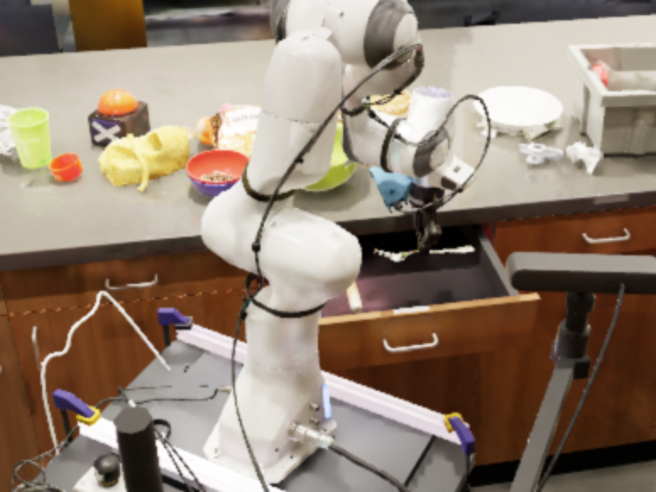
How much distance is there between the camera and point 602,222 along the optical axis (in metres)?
2.109

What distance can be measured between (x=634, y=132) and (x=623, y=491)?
1.002 meters

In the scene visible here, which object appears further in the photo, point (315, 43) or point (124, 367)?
point (124, 367)

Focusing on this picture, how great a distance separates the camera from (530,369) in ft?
7.694

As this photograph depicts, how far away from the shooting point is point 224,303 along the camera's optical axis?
2.067 m

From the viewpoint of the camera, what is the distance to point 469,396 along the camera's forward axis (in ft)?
7.739

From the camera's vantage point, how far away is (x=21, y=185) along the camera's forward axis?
2084 mm

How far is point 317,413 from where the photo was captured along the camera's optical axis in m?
1.536

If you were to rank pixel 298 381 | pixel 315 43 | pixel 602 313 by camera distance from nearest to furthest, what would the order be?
pixel 315 43
pixel 298 381
pixel 602 313

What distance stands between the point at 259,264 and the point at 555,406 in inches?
18.89

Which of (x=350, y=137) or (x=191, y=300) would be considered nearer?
(x=350, y=137)

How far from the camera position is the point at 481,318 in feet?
6.027

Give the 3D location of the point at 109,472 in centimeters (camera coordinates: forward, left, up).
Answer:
(141.3, 31.6, -32.7)

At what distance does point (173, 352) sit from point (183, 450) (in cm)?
26.2

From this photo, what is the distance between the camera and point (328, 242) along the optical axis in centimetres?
132.4

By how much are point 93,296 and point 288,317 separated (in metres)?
0.735

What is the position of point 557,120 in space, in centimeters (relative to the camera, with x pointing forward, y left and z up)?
(233.1, -55.6, 30.3)

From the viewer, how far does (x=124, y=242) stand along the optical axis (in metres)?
1.914

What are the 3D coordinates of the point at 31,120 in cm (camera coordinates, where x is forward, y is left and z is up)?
(215.9, 65.8, 27.8)

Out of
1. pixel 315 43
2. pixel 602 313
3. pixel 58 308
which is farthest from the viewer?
pixel 602 313

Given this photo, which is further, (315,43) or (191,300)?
(191,300)

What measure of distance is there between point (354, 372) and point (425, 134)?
30.20 inches

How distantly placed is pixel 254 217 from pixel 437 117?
18.95 inches
